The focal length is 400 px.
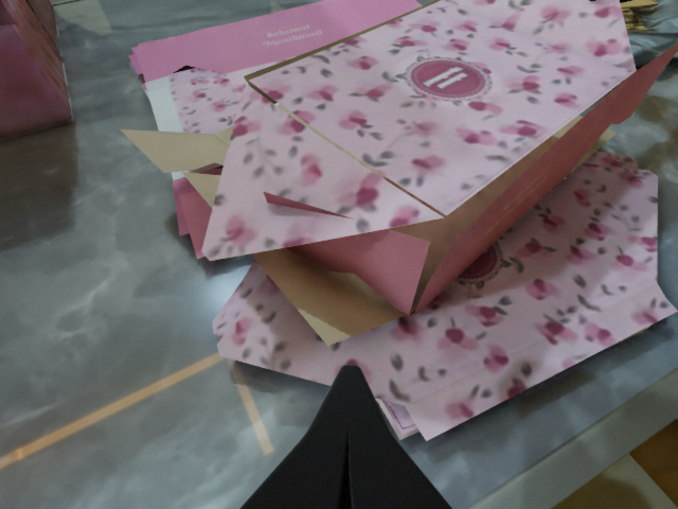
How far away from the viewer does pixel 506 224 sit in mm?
213

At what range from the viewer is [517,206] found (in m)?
0.203

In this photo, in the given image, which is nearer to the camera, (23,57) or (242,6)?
(23,57)

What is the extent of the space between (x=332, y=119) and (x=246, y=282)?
3.70 inches

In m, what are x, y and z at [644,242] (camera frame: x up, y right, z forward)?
(0.007, 0.165, 0.217)

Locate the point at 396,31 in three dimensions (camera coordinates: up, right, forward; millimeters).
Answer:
(122, 32, 219)

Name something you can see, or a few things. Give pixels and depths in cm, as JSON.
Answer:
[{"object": "pink floral box", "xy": [345, 147], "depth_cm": 15.5}]

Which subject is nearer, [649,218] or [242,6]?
[649,218]

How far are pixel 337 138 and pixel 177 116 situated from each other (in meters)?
0.192

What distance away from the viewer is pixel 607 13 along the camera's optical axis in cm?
20.7

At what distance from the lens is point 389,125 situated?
0.166 meters

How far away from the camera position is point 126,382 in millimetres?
190

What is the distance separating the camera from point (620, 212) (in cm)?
23.1

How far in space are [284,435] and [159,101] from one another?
26.6 cm

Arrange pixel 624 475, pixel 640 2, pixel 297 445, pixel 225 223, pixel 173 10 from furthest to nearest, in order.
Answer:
pixel 624 475 → pixel 173 10 → pixel 640 2 → pixel 225 223 → pixel 297 445

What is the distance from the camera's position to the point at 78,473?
167 mm

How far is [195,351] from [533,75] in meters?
0.211

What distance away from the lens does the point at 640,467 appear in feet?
2.647
